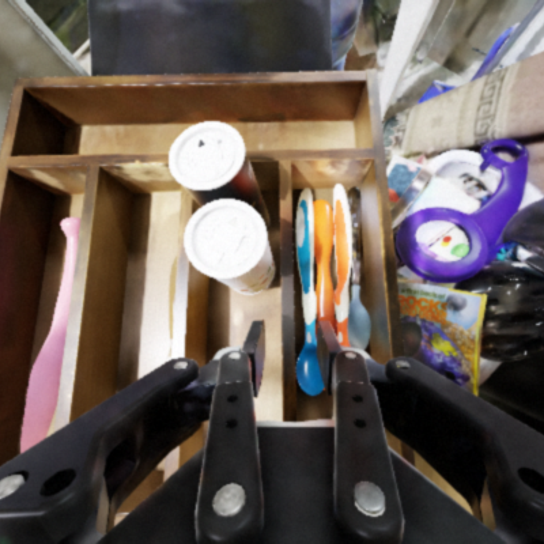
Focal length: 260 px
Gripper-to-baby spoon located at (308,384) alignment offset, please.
right: 1.3 centimetres, down: 5.3 centimetres
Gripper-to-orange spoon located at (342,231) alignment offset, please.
right: 4.2 centimetres, up: 5.4 centimetres
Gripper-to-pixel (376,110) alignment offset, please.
right: 6.5 centimetres, up: 14.5 centimetres
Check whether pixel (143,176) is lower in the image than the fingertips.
no
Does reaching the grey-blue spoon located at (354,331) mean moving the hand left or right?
right
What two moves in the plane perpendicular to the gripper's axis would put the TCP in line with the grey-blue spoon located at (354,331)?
right: 4.9 centimetres, down: 1.9 centimetres
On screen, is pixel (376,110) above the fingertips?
yes
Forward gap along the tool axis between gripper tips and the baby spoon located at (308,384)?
~3.1 centimetres
